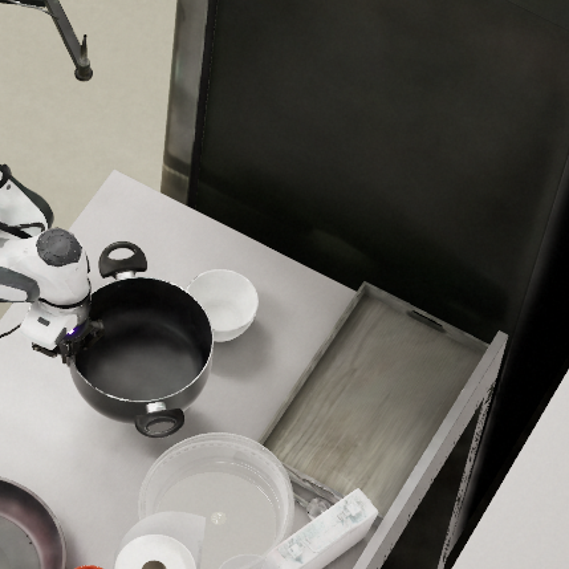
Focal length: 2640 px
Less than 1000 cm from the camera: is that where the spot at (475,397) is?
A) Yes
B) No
A) Yes
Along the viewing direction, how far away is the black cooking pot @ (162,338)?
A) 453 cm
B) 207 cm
A) 453 cm
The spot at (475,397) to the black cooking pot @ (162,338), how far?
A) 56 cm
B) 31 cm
A) 56 cm
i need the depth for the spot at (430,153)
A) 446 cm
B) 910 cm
A) 446 cm
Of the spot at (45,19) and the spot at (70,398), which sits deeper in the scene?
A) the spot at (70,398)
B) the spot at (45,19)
B) the spot at (45,19)
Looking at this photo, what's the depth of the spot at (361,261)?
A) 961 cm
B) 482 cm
B) 482 cm
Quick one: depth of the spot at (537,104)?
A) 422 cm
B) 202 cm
A) 422 cm
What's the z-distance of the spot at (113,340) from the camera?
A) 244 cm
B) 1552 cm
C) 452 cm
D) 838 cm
C) 452 cm
